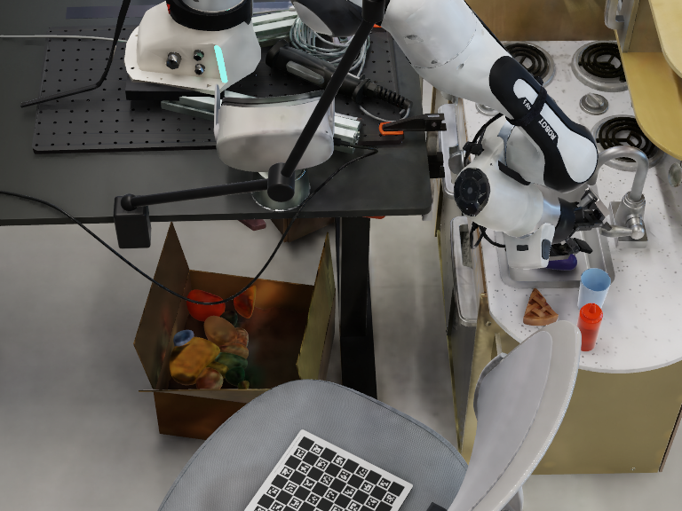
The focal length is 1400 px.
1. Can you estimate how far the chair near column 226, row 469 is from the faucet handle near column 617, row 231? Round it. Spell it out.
seventy-four centimetres
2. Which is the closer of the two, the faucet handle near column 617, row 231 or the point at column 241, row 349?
the faucet handle near column 617, row 231
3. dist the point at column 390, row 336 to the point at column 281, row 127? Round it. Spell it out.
ninety-three centimetres
